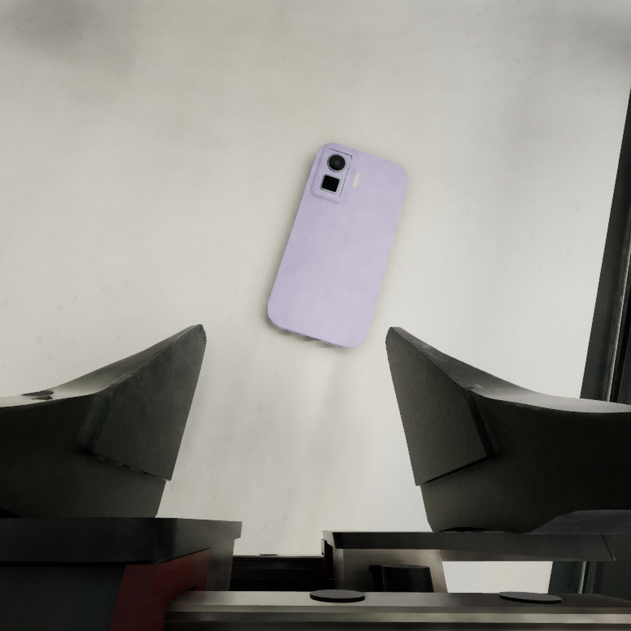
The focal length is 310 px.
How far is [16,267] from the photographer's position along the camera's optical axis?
0.691ft

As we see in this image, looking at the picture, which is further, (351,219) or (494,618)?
(351,219)

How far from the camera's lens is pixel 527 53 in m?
0.298

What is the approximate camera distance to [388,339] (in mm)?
151

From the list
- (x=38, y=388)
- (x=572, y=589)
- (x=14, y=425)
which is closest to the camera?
(x=14, y=425)

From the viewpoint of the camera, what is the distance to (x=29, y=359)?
0.203m

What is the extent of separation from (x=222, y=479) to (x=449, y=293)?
219mm

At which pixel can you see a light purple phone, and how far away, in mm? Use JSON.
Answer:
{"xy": [348, 195], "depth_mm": 238}

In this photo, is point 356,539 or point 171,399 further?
point 171,399

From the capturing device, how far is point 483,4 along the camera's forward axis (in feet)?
0.984

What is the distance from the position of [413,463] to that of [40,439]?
116 mm

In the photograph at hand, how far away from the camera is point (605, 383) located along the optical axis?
0.266 meters

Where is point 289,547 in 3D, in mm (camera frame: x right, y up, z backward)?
(-19, -159, -208)

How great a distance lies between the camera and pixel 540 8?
308 millimetres

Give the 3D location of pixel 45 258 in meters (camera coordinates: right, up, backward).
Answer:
(-0.197, 0.040, -0.214)

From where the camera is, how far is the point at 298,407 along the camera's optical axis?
0.222 meters

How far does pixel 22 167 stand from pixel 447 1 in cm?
39.1

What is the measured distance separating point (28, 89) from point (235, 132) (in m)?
0.162
